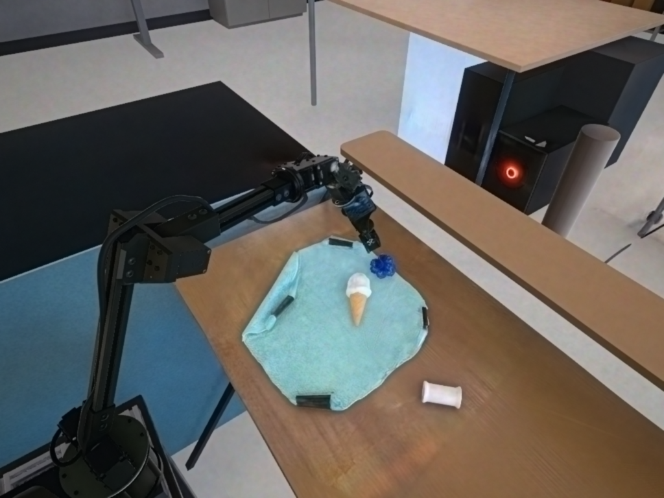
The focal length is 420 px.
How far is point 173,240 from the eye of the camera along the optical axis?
416 mm

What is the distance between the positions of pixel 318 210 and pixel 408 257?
228 mm

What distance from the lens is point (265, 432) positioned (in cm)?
56.7

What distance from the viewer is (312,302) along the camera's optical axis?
0.726 metres

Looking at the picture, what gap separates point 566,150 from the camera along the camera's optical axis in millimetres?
1878

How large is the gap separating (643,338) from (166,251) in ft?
1.851

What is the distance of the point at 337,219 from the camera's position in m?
0.895

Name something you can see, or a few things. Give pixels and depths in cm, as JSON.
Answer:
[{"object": "grey cylinder", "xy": [573, 194], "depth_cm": 153.9}, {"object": "blue bumpy toy", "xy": [383, 268], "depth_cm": 75.8}, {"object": "ice cream cone", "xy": [357, 303], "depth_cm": 69.5}, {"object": "white spool", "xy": [448, 393], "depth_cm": 58.0}]

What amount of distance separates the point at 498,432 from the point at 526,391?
8.3 centimetres

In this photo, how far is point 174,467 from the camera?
818mm

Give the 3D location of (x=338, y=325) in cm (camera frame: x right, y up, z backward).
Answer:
(1.1, -12.4, -69.2)

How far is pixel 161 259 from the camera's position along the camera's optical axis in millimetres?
393

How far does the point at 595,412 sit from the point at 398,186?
0.453 metres

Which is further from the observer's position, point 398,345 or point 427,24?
point 427,24

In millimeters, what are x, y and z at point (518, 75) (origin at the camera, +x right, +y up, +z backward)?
(820, 763, -1866)

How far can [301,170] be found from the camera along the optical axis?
55.2 centimetres

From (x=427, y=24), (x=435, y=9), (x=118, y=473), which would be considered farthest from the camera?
(x=435, y=9)

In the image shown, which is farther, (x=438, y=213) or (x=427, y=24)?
(x=427, y=24)
